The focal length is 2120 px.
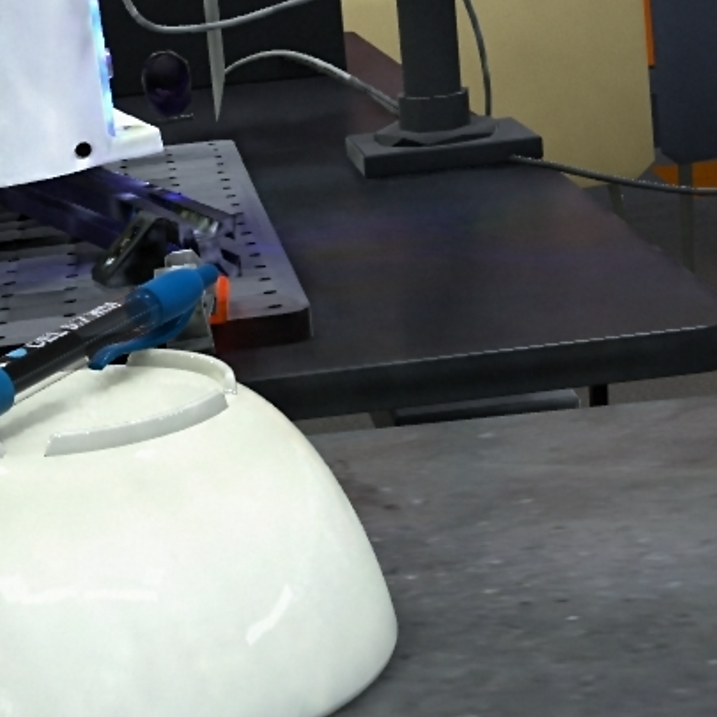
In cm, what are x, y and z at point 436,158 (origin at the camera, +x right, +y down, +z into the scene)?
(4.0, -10.4, 110.1)

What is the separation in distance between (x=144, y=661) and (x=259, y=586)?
0.028 metres

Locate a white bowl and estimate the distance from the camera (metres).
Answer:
(130, 638), 0.408 metres

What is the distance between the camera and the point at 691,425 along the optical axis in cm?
60.7

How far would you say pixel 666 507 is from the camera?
0.539 metres

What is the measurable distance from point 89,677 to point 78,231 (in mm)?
551

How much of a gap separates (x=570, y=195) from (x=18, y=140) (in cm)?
29.3

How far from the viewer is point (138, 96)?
1558mm

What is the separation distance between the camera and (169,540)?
415mm

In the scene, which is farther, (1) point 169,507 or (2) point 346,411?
(2) point 346,411

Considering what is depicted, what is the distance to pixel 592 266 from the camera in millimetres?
858

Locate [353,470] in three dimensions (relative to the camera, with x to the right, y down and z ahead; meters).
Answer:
(-0.001, 0.031, 0.594)

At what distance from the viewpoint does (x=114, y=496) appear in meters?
0.416

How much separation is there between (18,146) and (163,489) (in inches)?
17.56

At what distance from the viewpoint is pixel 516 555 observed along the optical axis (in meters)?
0.514

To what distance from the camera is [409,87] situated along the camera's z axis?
1122 millimetres
